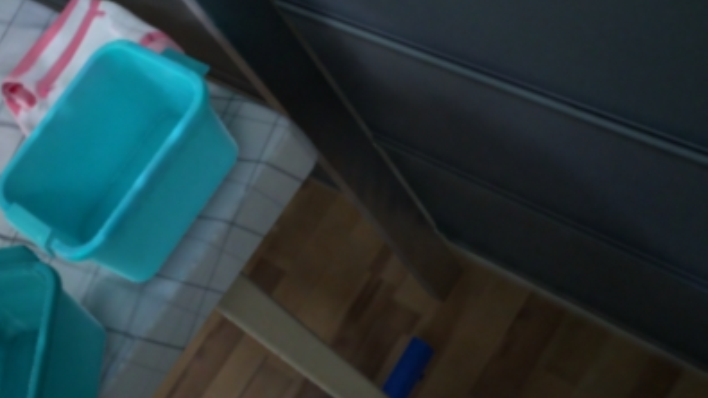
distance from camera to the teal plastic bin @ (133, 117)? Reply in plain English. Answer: The z-distance from the camera to the teal plastic bin @ (133, 117) is 92.9 cm.
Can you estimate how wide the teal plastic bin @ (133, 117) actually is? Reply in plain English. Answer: Edge to edge, the teal plastic bin @ (133, 117) spans about 16.3 cm.
